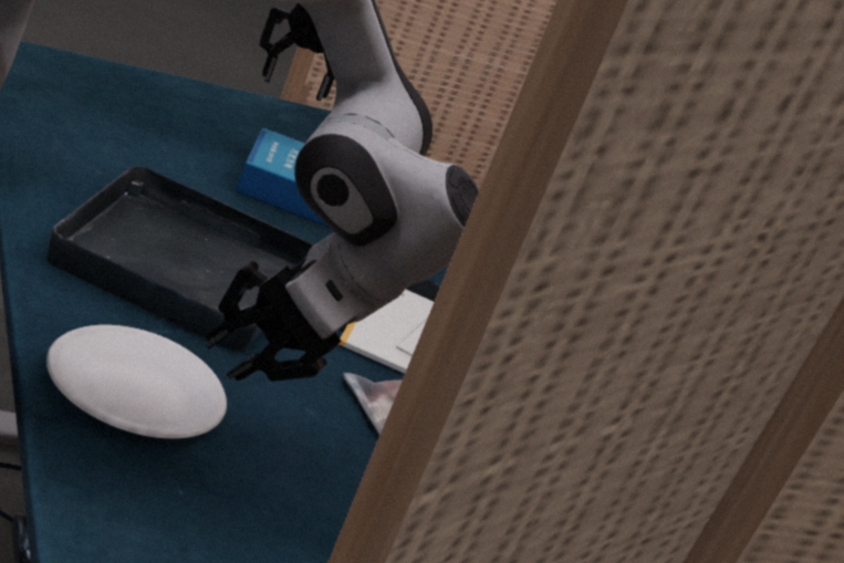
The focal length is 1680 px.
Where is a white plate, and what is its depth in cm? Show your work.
Pixel: (152, 368)
Edge pixels: (48, 351), (225, 410)
Apparent size = √((225 - 48)² + (410 - 351)²) = 187 px
True size ≈ 20.6 cm
Distance from the camera = focal length × true size / apparent size = 1680 × 20.6 / 187 = 185.1 cm
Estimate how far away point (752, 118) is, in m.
0.971
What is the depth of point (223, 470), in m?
1.802
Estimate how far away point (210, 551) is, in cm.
167.4
